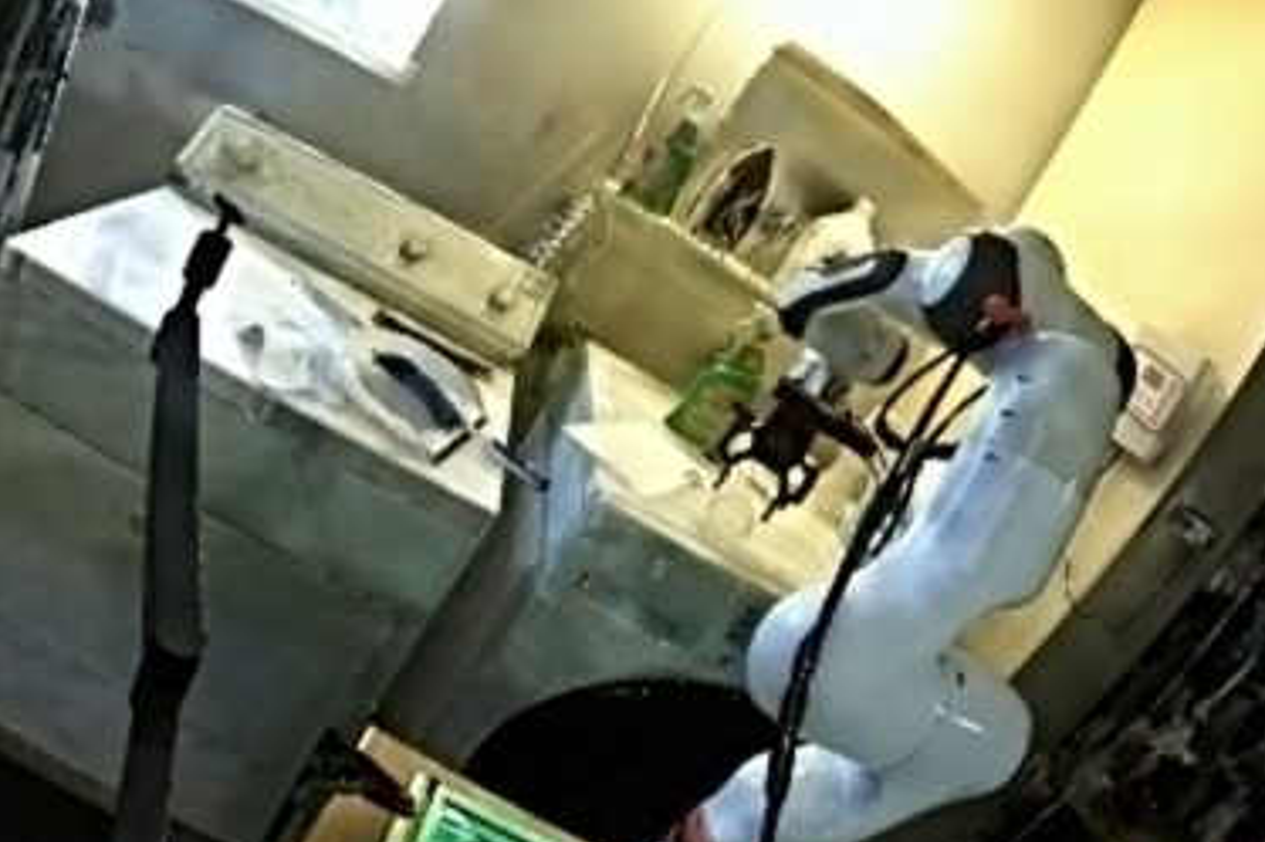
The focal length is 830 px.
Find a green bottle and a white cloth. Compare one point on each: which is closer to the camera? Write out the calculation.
Green bottle: pixel (745, 370), depth: about 137.6 cm
White cloth: pixel (647, 471), depth: about 117.0 cm
Compare the depths: 117.0 < 137.6
Closer to the camera: white cloth
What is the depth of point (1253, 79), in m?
1.144
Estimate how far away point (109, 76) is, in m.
1.688
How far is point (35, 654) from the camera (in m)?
1.104
